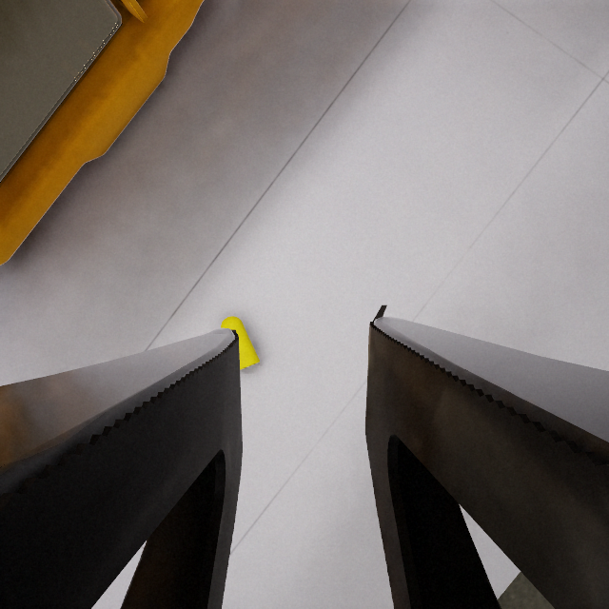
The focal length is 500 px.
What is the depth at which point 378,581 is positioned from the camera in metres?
0.228

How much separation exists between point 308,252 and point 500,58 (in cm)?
12.3

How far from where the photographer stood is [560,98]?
22.3cm

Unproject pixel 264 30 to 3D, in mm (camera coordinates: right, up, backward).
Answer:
(-19, 129, -235)

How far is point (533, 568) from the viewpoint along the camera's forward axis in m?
0.023

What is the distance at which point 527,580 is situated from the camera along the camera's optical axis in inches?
32.70

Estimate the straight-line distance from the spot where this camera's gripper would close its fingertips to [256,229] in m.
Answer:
0.170

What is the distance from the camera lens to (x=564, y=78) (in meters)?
0.223

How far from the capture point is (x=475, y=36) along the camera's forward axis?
0.226m

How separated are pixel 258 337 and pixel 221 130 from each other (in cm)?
9.9

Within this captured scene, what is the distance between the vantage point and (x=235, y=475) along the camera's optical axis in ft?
0.200

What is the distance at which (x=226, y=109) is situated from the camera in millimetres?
236

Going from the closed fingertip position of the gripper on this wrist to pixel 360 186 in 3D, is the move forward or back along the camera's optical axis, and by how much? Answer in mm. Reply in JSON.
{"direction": "forward", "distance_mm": 159}

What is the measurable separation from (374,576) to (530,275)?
154 millimetres

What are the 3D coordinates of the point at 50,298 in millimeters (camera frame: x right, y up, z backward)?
(-124, 3, -243)

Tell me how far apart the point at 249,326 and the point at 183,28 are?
0.138 meters

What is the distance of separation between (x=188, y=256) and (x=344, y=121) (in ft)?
0.317

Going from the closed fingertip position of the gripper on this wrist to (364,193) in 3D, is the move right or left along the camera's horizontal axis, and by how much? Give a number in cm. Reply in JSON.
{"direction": "right", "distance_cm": 2.8}

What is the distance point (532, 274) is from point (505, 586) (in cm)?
14.0

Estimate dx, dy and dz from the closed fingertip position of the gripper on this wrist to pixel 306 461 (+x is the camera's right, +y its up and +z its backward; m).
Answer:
(0.001, -0.064, -0.160)

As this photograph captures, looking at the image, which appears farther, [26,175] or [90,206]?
[90,206]

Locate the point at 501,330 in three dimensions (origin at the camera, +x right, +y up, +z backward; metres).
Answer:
(0.089, -0.012, -0.224)

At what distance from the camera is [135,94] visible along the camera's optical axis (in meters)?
0.228

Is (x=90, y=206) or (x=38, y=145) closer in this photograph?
(x=38, y=145)

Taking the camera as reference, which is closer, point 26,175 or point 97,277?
point 26,175
